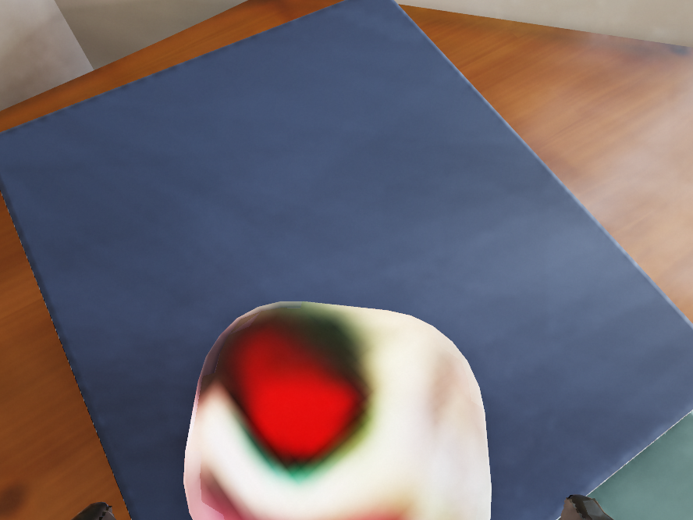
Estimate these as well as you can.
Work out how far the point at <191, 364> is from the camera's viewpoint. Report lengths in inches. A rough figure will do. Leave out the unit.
5
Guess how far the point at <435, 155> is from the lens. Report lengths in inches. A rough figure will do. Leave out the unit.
7
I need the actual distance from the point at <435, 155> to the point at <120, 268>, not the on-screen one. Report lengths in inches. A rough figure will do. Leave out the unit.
4
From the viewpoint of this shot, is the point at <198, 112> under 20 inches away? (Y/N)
Y
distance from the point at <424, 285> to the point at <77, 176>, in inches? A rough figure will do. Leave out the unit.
5
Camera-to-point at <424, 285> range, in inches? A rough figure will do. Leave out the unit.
6
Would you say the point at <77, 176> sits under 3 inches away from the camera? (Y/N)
N
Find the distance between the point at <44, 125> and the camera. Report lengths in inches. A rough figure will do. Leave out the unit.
7
